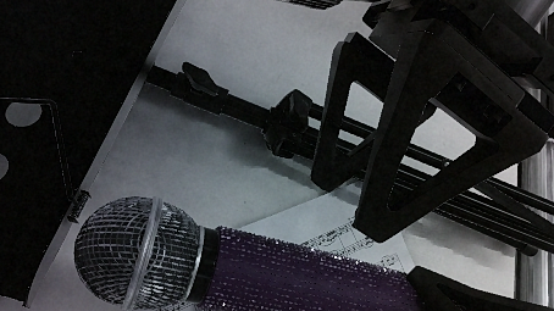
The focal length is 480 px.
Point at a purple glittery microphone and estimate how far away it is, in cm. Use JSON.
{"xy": [183, 253], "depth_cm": 20.2}
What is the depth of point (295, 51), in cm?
49.7
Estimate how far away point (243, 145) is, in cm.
43.9
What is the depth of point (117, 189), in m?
0.381
